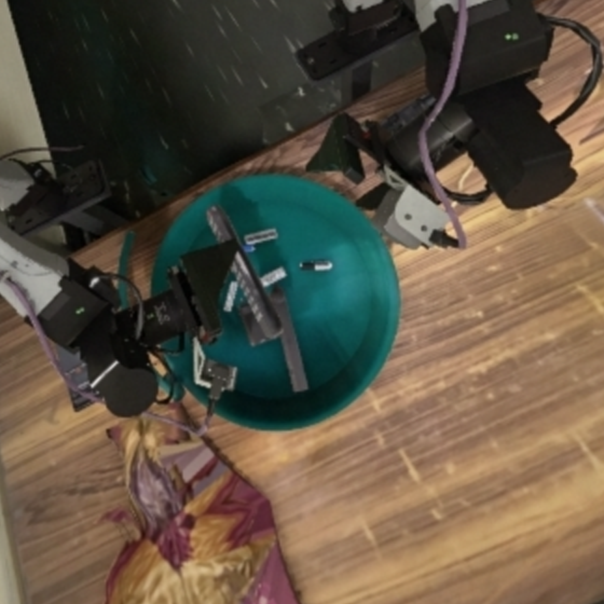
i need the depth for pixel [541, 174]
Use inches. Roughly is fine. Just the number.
15
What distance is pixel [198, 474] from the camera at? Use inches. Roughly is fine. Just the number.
28
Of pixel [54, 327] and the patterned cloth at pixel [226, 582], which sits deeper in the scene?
patterned cloth at pixel [226, 582]
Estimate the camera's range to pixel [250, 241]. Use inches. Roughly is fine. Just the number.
29
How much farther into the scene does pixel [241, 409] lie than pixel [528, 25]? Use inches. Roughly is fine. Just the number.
14
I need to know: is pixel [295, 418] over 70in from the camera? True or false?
False.
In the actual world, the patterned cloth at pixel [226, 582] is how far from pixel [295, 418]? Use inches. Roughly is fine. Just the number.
8
